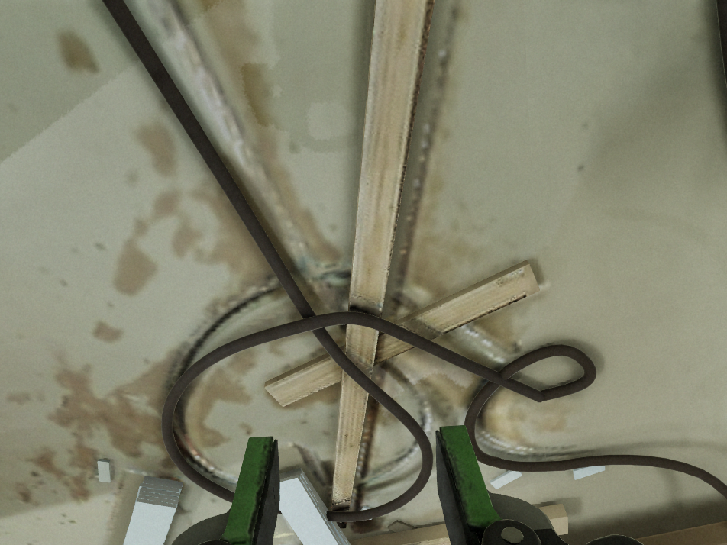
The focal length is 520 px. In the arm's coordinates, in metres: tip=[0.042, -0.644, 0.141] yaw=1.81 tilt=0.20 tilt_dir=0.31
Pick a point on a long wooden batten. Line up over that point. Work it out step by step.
Long wooden batten: pixel (401, 69)
Going straight down, the gripper lands at: (342, 243)
Gap right in the image ≈ 0.030 m
Gap up in the image ≈ 0.088 m
Image right, in the arm's axes = (cos(yaw), sin(yaw)) = (cos(1.81), sin(1.81)) = (-0.237, 0.972)
Image up, in the arm's axes = (-sin(yaw), cos(yaw)) = (-0.972, -0.237)
Move = gap right × image right + gap up × image up = 0.030 × (-0.237, 0.972) + 0.088 × (-0.972, -0.237) = (-0.093, 0.008) m
Target = tip + move = (0.042, -0.644) + (-0.093, 0.008) = (-0.051, -0.636) m
Distance to move = √((-0.093)² + 0.008²) = 0.093 m
Already lined up (within 0.02 m)? 0.093 ≥ 0.02, so no
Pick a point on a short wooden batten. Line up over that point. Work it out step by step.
Short wooden batten: pixel (478, 305)
Going straight down, the gripper lands at: (342, 243)
Gap right in the image ≈ 0.077 m
Gap up in the image ≈ -0.044 m
Image right, in the arm's axes = (cos(yaw), sin(yaw)) = (cos(1.81), sin(1.81)) = (-0.237, 0.972)
Image up, in the arm's axes = (-sin(yaw), cos(yaw)) = (-0.972, -0.237)
Move = gap right × image right + gap up × image up = 0.077 × (-0.237, 0.972) + (-0.044) × (-0.972, -0.237) = (0.025, 0.085) m
Target = tip + move = (0.042, -0.644) + (0.025, 0.085) = (0.067, -0.559) m
Distance to move = √(0.025² + 0.085²) = 0.089 m
Already lined up (within 0.02 m)? 0.089 ≥ 0.02, so no
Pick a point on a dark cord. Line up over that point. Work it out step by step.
Dark cord: pixel (406, 336)
Going straight down, the gripper lands at: (342, 243)
Gap right in the image ≈ 0.033 m
Gap up in the image ≈ -0.054 m
Image right, in the arm's axes = (cos(yaw), sin(yaw)) = (cos(1.81), sin(1.81)) = (-0.237, 0.972)
Image up, in the arm's axes = (-sin(yaw), cos(yaw)) = (-0.972, -0.237)
Move = gap right × image right + gap up × image up = 0.033 × (-0.237, 0.972) + (-0.054) × (-0.972, -0.237) = (0.045, 0.045) m
Target = tip + move = (0.042, -0.644) + (0.045, 0.045) = (0.087, -0.599) m
Distance to move = √(0.045² + 0.045²) = 0.064 m
Already lined up (within 0.02 m)? 0.064 ≥ 0.02, so no
